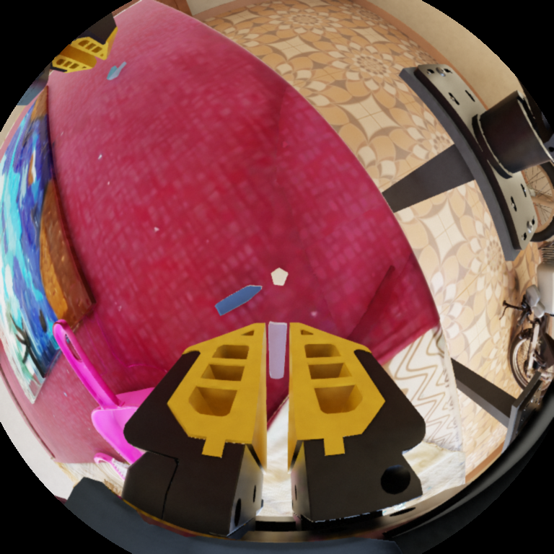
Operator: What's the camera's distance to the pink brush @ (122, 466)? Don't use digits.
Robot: One hundred forty-four millimetres.
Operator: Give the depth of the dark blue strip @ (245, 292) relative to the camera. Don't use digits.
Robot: One hundred twenty-seven millimetres.
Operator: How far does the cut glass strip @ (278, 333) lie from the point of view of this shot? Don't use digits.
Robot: Eighty-nine millimetres.
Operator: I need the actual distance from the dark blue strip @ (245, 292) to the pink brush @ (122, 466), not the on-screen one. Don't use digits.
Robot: Two hundred ninety millimetres.
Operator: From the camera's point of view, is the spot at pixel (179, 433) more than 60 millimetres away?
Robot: No.
